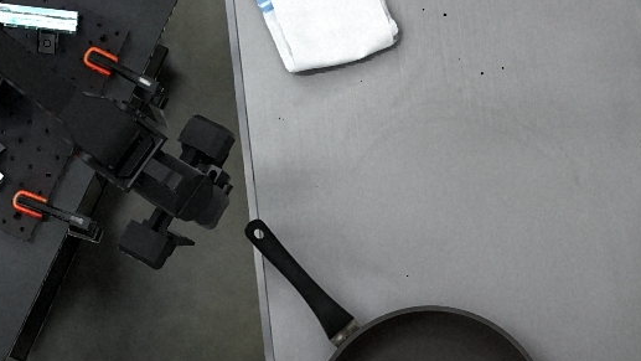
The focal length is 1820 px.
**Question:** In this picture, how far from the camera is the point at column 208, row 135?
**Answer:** 7.1 ft

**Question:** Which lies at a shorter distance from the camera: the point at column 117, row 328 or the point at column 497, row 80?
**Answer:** The point at column 497, row 80

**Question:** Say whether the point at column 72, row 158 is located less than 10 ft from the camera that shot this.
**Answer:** Yes

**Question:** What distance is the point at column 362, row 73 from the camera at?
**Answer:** 7.9 ft

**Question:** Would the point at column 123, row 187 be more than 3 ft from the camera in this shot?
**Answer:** Yes

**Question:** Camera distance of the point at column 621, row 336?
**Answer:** 7.9 ft

